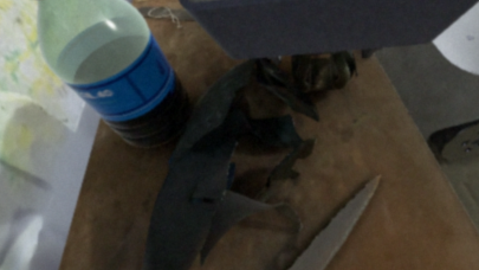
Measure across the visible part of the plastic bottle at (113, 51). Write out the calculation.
Physical size ≈ 7.6 cm
Edge pixels: (74, 91), (145, 20)
Apparent size = √((145 - 74)² + (91 - 20)²) = 100 px
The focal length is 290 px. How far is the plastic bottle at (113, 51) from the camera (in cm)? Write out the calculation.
Depth = focal length × physical size / apparent size = 290 × 7.6 / 100 = 22.0 cm
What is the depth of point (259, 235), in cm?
23.0
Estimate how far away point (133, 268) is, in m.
0.23
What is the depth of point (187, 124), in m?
0.30
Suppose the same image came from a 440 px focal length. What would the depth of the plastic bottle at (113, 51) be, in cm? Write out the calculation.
Depth = focal length × physical size / apparent size = 440 × 7.6 / 100 = 33.4 cm
